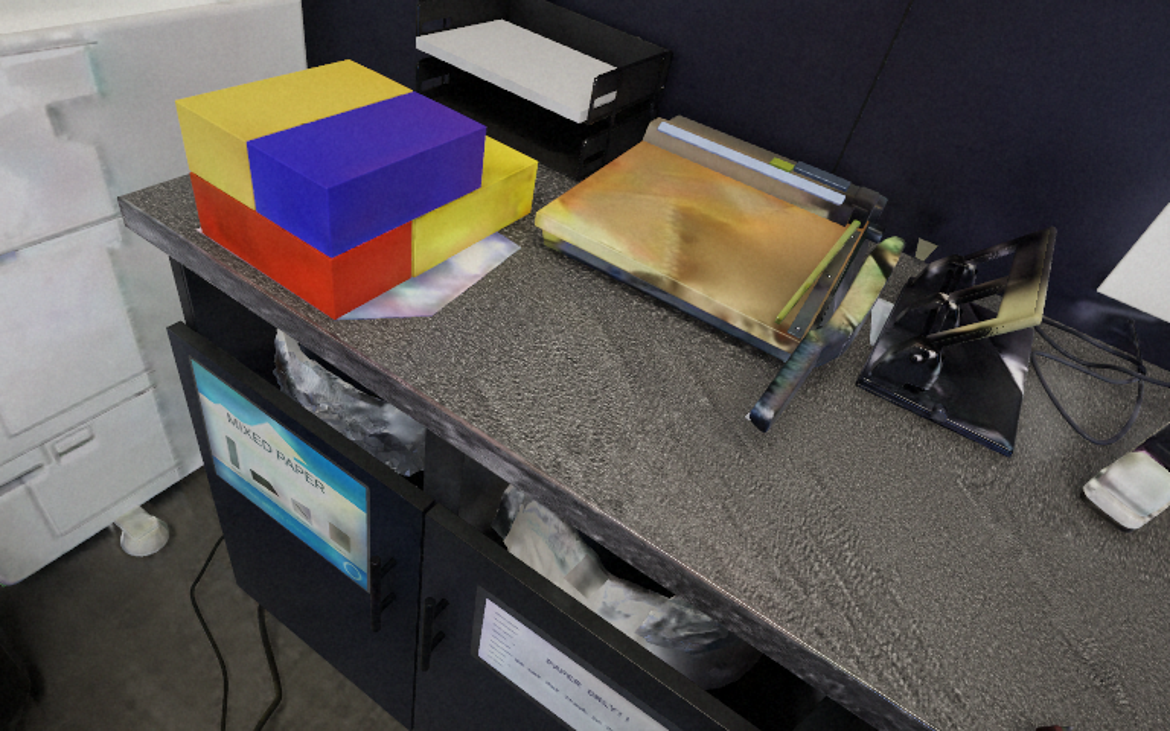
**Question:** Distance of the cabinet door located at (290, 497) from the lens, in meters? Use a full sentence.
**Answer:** By my estimate, the cabinet door located at (290, 497) is 0.876m from the camera.

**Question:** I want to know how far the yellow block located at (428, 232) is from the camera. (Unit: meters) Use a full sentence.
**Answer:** The photo places the yellow block located at (428, 232) at a depth of 0.669m.

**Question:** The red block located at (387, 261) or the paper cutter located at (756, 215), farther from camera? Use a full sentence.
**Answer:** Of the two, the red block located at (387, 261) and the paper cutter located at (756, 215), the farther is the paper cutter.

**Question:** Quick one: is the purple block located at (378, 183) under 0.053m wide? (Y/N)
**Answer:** N.

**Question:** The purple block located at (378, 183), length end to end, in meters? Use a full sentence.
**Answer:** The longest measurement of the purple block located at (378, 183) is around 0.214m.

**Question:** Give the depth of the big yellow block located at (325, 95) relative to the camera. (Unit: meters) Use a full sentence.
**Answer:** The photo places the big yellow block located at (325, 95) at a depth of 0.649m.

